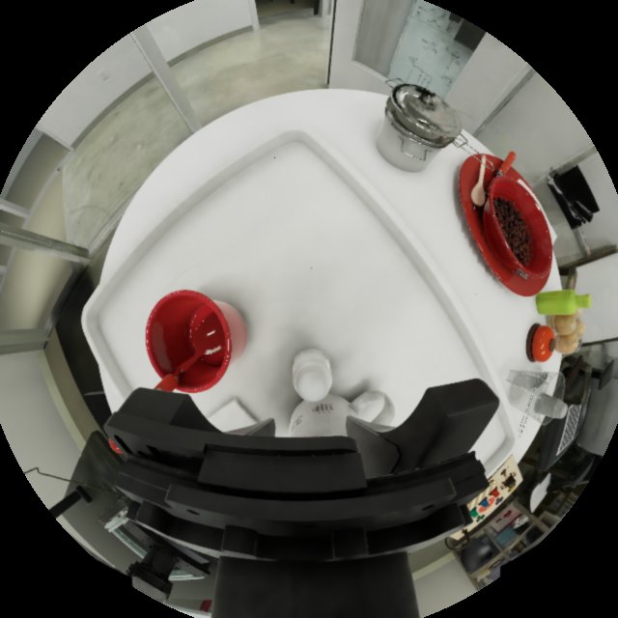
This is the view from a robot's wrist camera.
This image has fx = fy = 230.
camera-nearest of the small white shaker located at <315, 370> and pixel <214, 126>: the small white shaker located at <315, 370>
farther from viewpoint the red bowl located at <543, 251> vs pixel <151, 331>: the red bowl located at <543, 251>
Distance (the small white shaker located at <315, 370>, pixel <266, 238>): 162 mm
lens-to-pixel <445, 297> distance: 239 mm
